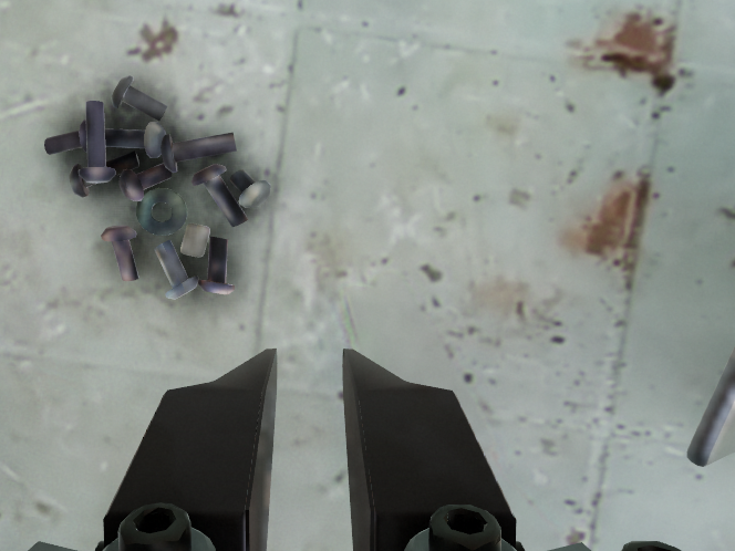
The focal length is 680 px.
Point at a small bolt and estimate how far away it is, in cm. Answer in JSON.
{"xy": [126, 272], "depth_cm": 17.4}
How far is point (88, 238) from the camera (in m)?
0.178
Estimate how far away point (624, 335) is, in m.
0.180
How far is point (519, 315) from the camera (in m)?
0.179
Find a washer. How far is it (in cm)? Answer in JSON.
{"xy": [146, 207], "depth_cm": 17.5}
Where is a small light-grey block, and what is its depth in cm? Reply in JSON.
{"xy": [198, 238], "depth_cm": 17.4}
